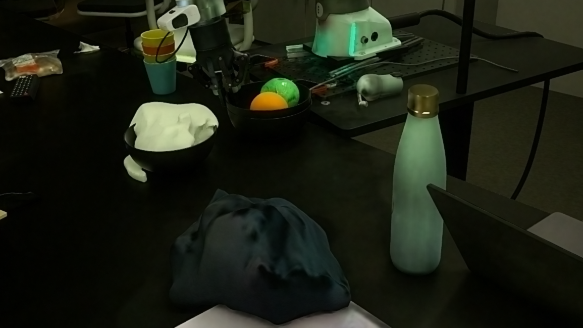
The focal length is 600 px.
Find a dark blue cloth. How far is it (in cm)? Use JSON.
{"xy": [246, 234], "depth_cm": 71.6}
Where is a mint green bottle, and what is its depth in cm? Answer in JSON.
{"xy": [408, 217], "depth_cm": 76.1}
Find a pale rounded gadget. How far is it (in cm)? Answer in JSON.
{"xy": [386, 85], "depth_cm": 129.5}
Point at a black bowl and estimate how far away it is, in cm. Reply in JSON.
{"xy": [152, 162], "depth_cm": 104.7}
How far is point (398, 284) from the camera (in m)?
0.79
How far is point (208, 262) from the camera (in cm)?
72.5
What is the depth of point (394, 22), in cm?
152.1
